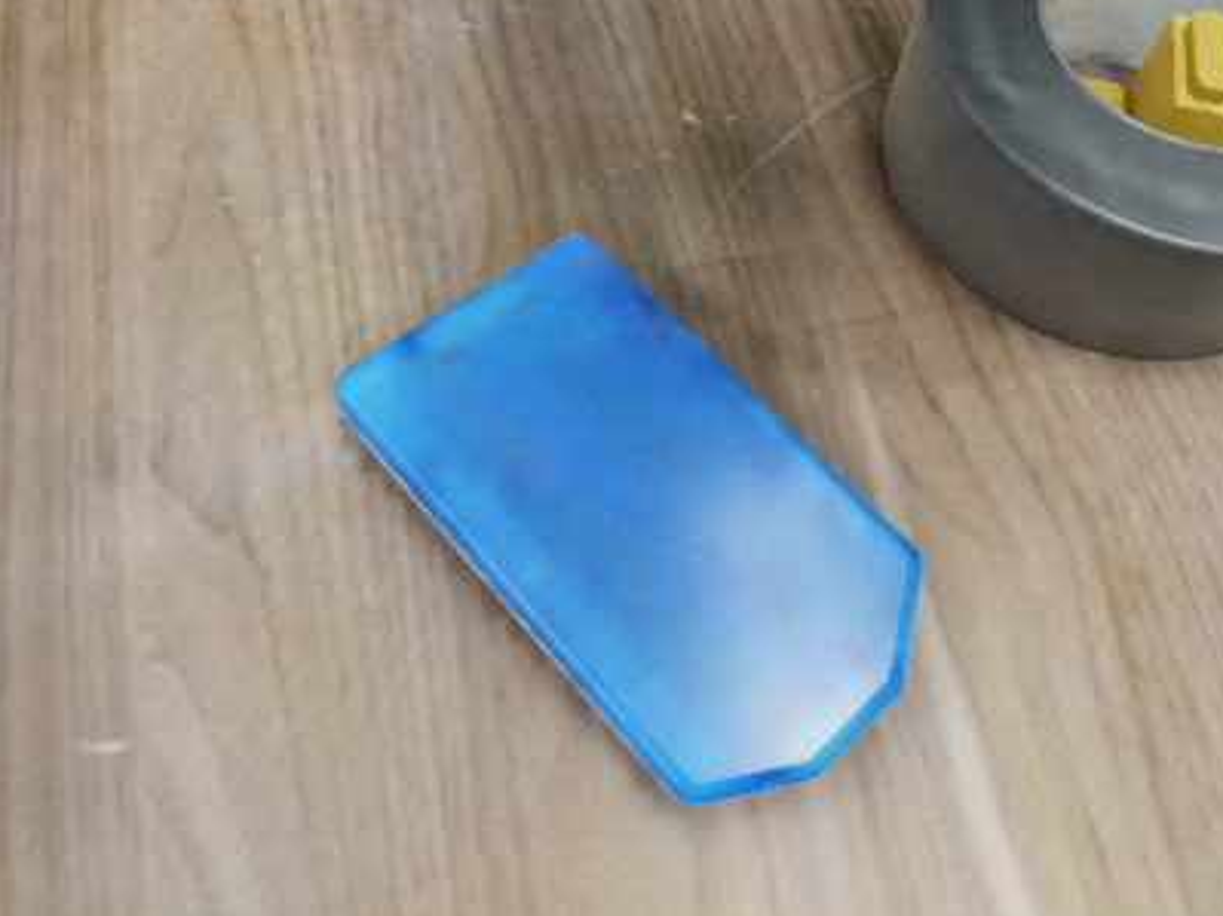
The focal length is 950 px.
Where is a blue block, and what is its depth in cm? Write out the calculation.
Position in the image: (583, 461)
Edges: (466, 295), (852, 741)
Span in the image = √((852 - 466)² + (741 - 295)²) = 590 px
Actual span ≈ 13.2 cm
Depth = focal length · actual span / span in the image = 950 · 13.2 / 590 = 21.3 cm
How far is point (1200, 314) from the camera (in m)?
0.229
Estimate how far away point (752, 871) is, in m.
0.198
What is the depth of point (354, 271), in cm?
25.1
